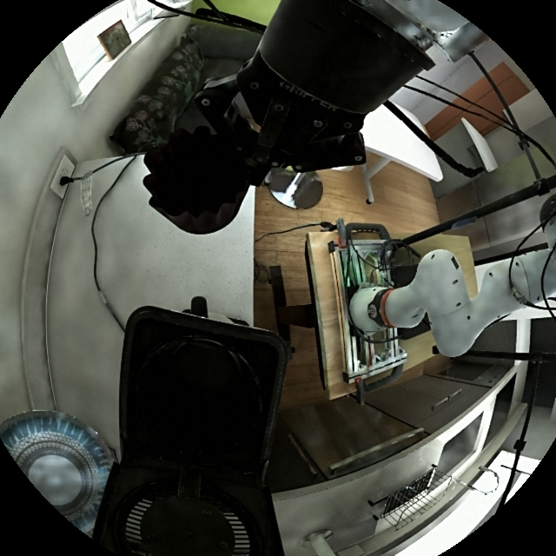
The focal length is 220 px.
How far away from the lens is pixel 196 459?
0.179 meters

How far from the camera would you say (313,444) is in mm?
861

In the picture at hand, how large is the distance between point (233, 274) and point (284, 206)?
1.231 meters

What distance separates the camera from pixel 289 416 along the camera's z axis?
119.5 centimetres

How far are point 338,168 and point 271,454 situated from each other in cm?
149.4

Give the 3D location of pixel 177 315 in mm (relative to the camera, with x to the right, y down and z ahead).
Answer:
(-98, 37, 199)

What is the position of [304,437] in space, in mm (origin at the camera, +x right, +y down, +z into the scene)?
(137, 827, 935)

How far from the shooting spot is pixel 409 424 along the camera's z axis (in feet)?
2.897

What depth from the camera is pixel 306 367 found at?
1503mm

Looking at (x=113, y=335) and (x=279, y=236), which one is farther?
(x=279, y=236)

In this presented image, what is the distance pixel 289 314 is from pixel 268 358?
911 millimetres

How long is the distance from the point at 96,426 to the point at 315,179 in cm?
204.9

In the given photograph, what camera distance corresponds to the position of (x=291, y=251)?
160.2cm

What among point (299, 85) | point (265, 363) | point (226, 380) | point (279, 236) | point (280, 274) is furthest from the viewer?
point (279, 236)

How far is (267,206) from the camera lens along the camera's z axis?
1.606 m

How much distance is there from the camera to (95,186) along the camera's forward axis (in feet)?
1.555

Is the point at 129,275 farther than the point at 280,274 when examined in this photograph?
No
